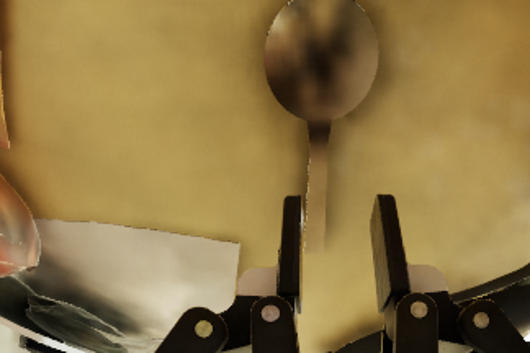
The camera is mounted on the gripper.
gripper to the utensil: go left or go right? Left
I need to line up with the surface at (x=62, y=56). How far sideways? 98 millimetres left
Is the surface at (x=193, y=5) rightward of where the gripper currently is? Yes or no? No
